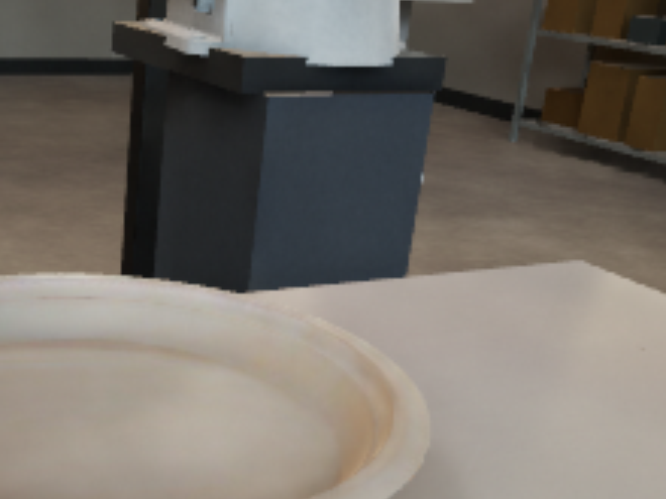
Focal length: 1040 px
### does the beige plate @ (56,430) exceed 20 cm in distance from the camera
Yep.

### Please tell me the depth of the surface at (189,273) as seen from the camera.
78.6 cm.

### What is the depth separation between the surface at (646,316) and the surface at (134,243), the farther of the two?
85.5 cm.

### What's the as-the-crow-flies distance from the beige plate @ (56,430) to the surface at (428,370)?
17.3 cm.

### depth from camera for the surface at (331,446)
37.4 cm.

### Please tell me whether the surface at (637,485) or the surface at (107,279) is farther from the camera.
The surface at (107,279).

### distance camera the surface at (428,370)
45.6 cm.

